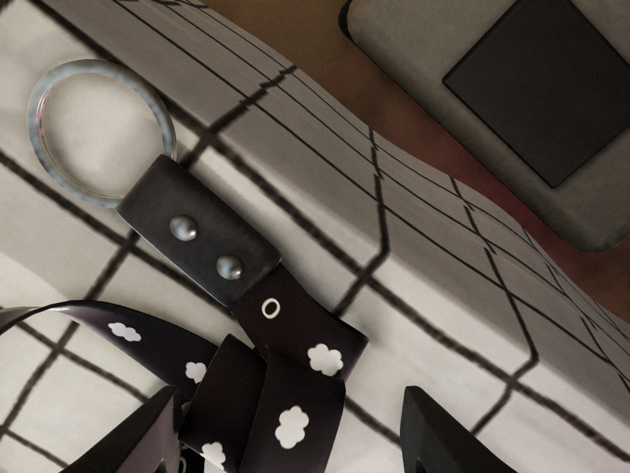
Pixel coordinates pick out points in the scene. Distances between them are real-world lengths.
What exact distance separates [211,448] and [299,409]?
0.064 feet

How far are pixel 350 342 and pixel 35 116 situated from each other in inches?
3.04

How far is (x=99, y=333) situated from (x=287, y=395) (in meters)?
0.054

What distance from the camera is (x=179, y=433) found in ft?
0.337

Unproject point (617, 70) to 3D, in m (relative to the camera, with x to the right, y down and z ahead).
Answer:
(0.338, -0.185, 0.575)

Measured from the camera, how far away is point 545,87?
0.590 m

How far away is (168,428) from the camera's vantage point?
10.0cm

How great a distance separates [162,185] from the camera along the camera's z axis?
0.334ft

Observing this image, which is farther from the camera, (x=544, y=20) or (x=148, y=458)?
(x=544, y=20)

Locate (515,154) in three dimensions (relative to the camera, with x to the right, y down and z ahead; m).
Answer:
(0.247, -0.100, 0.633)

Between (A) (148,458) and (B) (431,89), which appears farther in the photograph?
(B) (431,89)

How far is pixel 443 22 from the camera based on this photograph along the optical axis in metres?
0.579

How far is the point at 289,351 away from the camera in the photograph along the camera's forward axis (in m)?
0.106

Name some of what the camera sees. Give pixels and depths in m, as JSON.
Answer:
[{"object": "black printed lanyard", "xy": [272, 432], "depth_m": 0.098}]

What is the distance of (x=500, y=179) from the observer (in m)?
0.676

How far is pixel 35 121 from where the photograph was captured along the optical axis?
10.2 cm

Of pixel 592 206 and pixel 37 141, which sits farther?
pixel 592 206

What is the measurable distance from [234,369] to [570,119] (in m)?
0.610
